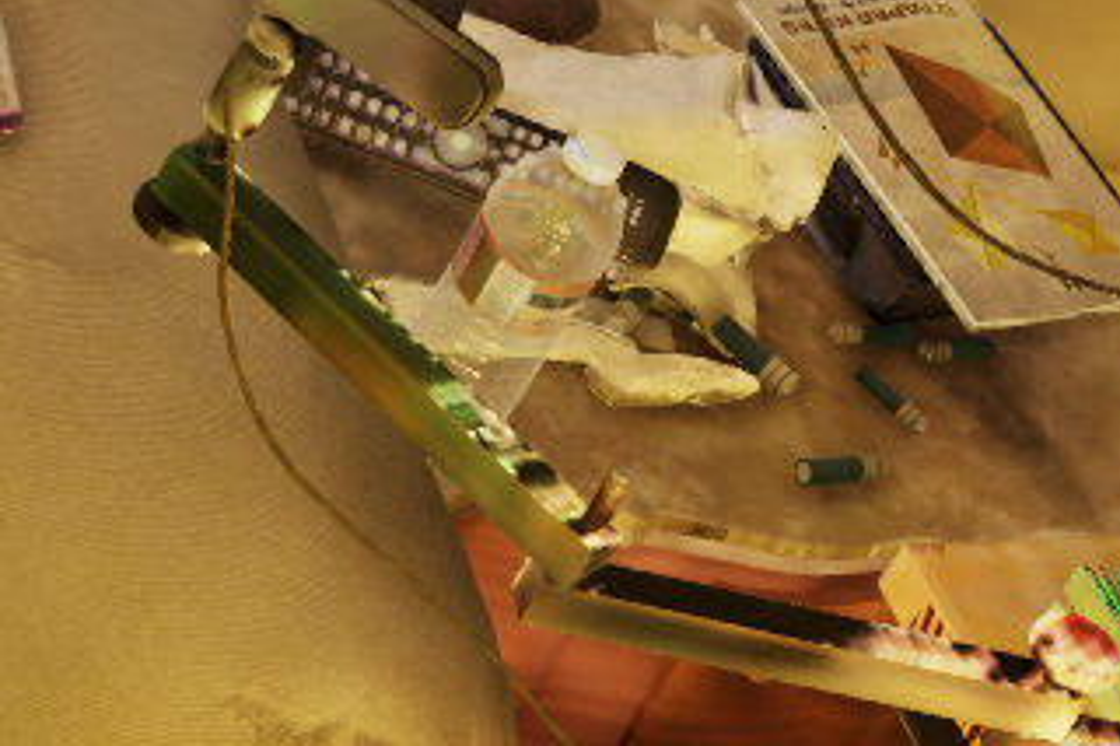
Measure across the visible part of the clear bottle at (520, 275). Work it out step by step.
Actual size ≈ 6.1 cm
Opposite edges: (465, 239), (574, 311)
Size in the image = √((574 − 465)² + (311 − 239)²) = 131 px
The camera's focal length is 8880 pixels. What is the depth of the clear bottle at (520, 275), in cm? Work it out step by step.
Depth = focal length × actual size / size in the image = 8880 × 6.1 / 131 = 413.5 cm
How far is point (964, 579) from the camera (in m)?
3.987
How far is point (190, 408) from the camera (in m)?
3.941
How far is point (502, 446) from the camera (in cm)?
353.7
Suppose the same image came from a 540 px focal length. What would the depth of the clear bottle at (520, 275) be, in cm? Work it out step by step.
Depth = focal length × actual size / size in the image = 540 × 6.1 / 131 = 25.1 cm
